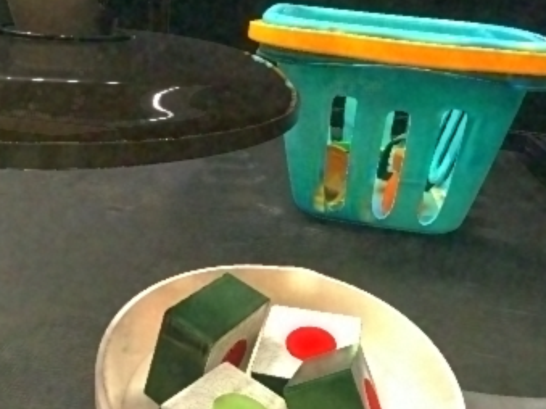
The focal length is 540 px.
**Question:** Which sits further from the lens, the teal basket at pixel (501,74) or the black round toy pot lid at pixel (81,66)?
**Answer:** The teal basket is the more distant one.

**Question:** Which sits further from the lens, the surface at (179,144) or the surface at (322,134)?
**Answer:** The surface at (322,134) is the more distant one.

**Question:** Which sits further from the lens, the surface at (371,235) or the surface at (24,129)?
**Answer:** The surface at (371,235) is the more distant one.

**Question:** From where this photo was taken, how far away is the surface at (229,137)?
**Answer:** It's about 9.7 centimetres away.

